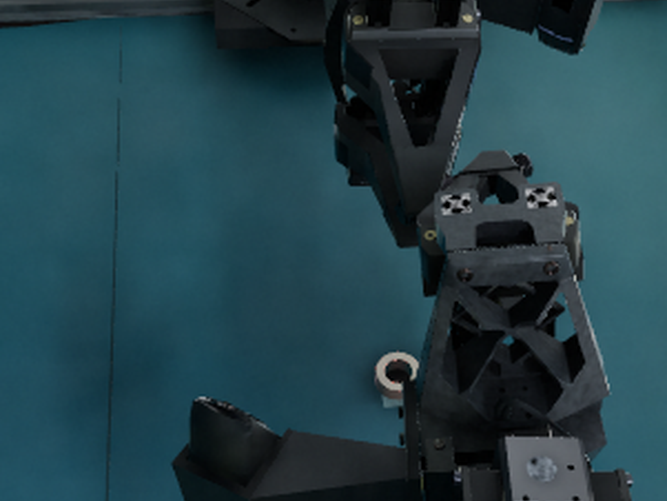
The surface at (346, 134) and the surface at (643, 251) differ in depth, and the closer of them is the surface at (346, 134).
Looking through the camera, the surface at (151, 340) is about 64.3 cm away.
Judging by eye, the surface at (364, 129) is 53.3 cm from the camera.
